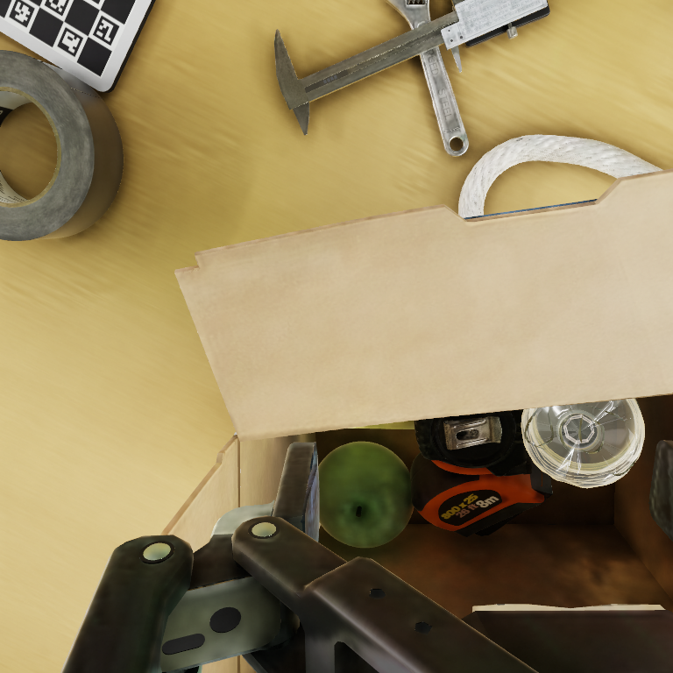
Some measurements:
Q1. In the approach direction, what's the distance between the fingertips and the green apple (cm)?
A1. 21.5

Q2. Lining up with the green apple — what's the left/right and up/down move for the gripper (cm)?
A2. 2.2 to the left, 14.2 down

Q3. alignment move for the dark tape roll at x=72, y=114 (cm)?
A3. 22.0 to the left, 10.8 up

